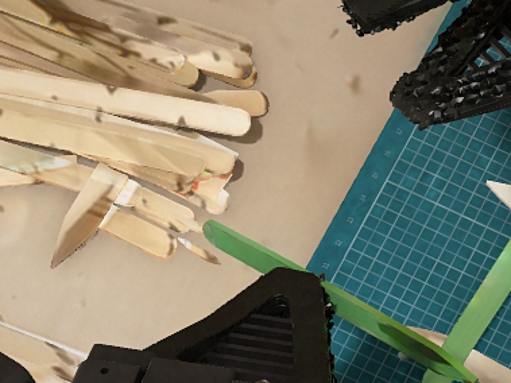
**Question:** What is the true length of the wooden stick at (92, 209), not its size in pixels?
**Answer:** 43 millimeters

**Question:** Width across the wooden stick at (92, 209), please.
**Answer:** 12 millimeters

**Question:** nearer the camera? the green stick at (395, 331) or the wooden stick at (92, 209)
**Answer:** the green stick

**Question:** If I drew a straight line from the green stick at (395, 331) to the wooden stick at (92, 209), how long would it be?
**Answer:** 226 millimeters

